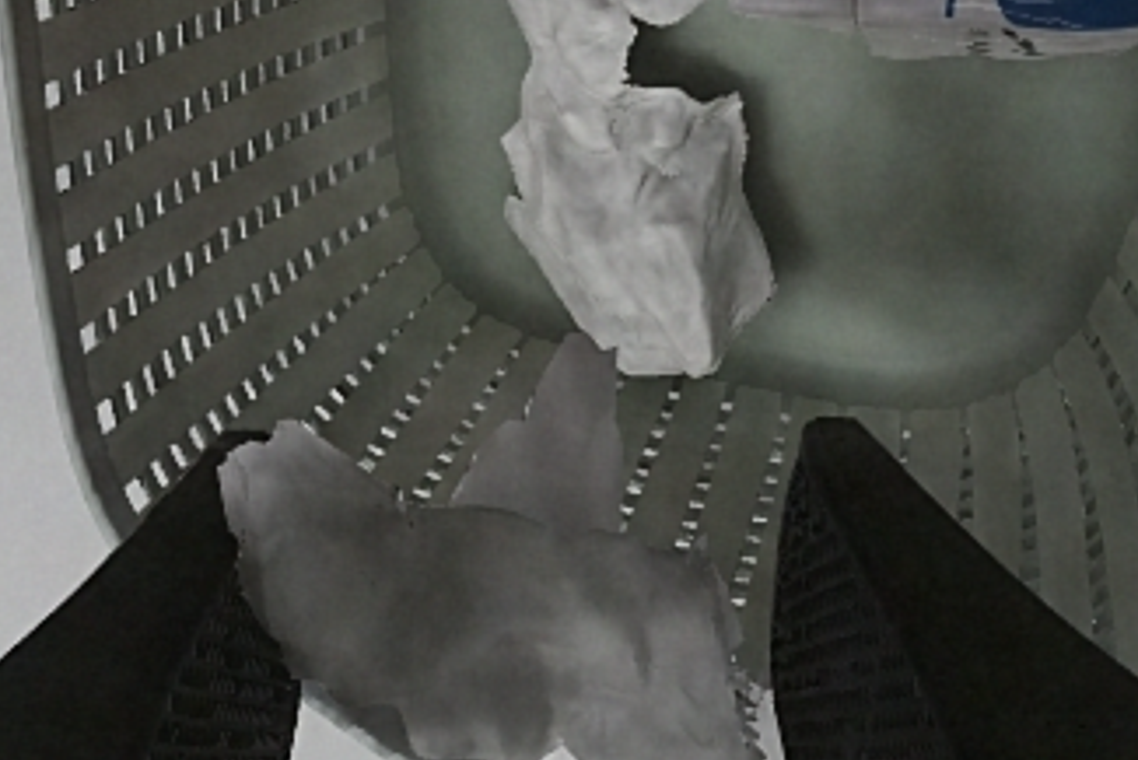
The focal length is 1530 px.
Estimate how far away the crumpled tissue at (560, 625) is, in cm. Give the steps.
Physical size ≈ 2.9 cm
Edges: (329, 695), (720, 578)
Size in pixels = √((720 - 329)² + (695 - 578)²) = 408 px
Depth = focal length · physical size / size in pixels = 1530 · 2.9 / 408 = 10.9 cm
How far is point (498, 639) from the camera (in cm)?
11.0
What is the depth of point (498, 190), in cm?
27.4
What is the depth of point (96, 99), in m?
0.203
